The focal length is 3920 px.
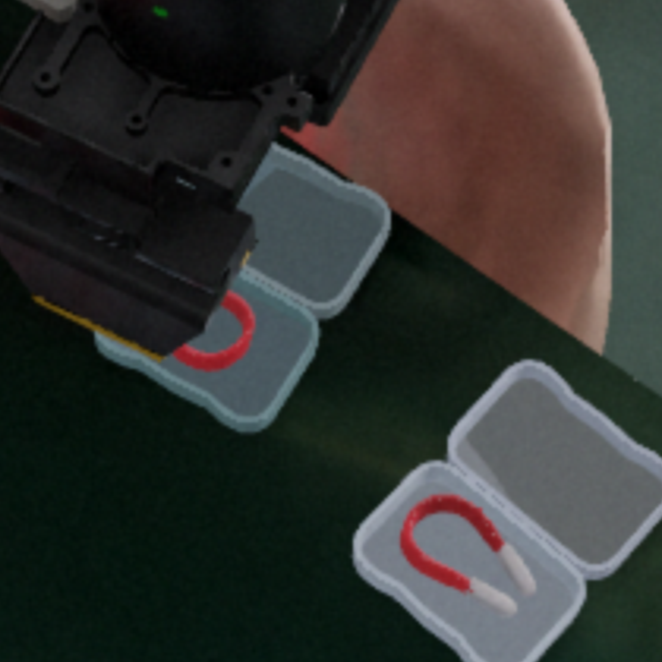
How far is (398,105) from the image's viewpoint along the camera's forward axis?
4.763 feet

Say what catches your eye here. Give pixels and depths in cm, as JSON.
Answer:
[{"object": "red u-shaped band", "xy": [417, 562], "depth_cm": 103.8}]

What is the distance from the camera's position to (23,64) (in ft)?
2.885

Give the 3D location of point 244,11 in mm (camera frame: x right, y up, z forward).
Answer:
(-19, 69, 840)

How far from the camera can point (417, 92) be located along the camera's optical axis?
1.442 metres

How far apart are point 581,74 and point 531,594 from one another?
0.346 meters

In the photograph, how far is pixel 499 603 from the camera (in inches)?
40.79

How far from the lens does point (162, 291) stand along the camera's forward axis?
893mm

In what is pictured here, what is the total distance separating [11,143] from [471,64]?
544 millimetres

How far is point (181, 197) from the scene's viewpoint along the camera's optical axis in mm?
891

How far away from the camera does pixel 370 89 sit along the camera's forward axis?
4.767 feet

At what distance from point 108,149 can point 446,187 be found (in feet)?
1.927

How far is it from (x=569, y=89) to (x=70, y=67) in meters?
0.495

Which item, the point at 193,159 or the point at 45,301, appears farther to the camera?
the point at 45,301

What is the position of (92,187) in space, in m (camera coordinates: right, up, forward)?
(-0.054, 0.032, 0.884)

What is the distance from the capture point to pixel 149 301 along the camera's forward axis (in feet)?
2.936
